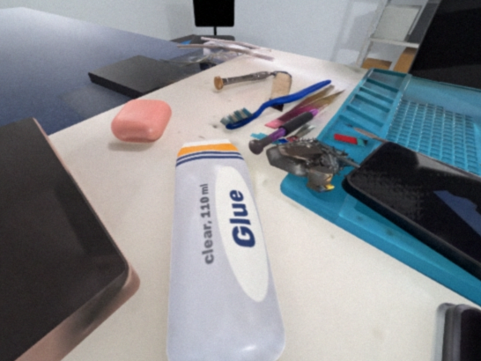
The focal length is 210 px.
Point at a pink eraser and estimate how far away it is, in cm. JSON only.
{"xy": [135, 124], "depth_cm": 19.2}
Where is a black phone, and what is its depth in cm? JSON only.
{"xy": [447, 214], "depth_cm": 12.2}
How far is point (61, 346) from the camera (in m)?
0.09
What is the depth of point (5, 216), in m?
0.12
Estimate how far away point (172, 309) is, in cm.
8.5
